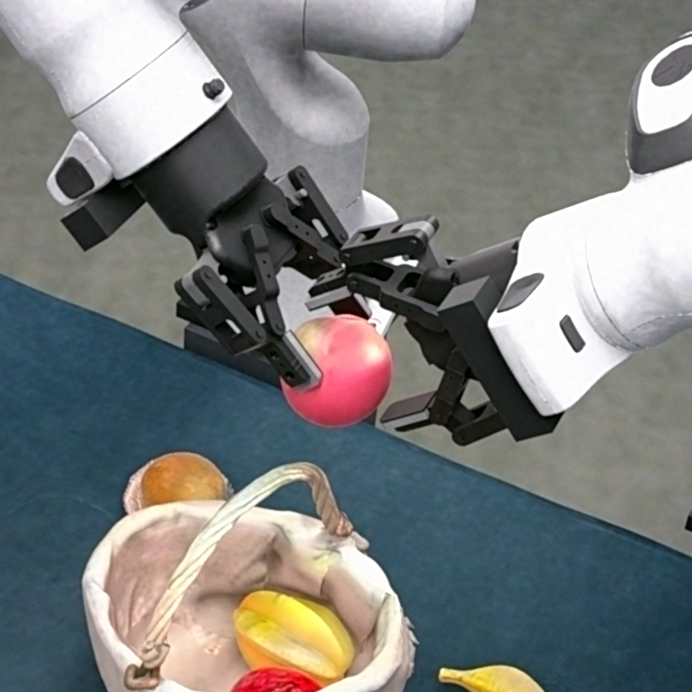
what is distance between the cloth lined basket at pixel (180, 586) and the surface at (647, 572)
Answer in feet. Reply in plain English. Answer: I'd say 1.5 feet.
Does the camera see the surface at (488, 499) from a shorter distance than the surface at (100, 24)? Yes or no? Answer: No.
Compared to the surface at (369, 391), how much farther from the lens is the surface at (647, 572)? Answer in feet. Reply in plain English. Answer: Roughly 1.1 feet farther from the camera.
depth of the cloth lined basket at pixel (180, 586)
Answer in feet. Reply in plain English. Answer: About 3.8 feet from the camera.
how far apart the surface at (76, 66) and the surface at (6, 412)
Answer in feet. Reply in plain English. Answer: 1.8 feet
